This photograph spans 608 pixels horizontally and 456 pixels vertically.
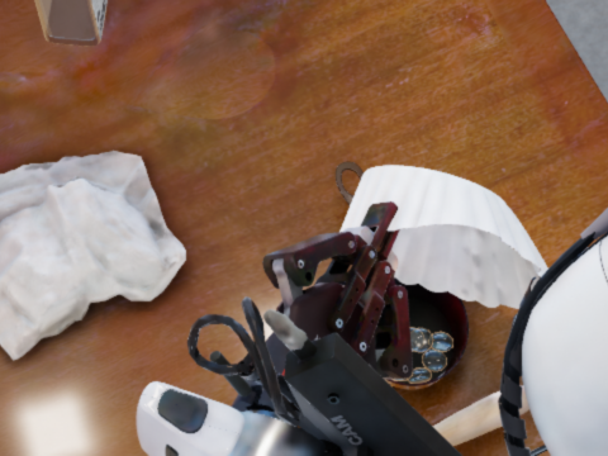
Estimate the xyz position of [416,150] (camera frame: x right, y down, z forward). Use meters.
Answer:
(0.083, -0.057, 1.643)

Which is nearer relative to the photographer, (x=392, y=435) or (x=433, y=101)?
(x=392, y=435)

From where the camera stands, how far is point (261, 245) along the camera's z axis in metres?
1.617

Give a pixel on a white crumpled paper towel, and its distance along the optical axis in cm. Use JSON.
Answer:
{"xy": [79, 213], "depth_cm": 158.9}

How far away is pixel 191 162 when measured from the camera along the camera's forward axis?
5.388ft

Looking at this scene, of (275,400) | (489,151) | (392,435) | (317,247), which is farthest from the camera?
(489,151)

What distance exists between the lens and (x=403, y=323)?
1416mm

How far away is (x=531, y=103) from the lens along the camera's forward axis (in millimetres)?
1655

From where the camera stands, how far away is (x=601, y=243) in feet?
3.654

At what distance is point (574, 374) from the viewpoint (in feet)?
3.586

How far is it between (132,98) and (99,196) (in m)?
0.098

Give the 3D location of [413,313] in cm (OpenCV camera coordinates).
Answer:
(7.8, 6.1, 159.2)

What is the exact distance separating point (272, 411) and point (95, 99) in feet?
1.303

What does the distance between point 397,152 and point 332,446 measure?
382 millimetres

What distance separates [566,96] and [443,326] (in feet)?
0.672

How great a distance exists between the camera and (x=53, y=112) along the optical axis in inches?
65.34

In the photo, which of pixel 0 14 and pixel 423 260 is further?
pixel 0 14

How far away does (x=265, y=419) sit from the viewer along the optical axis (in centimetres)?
131.0
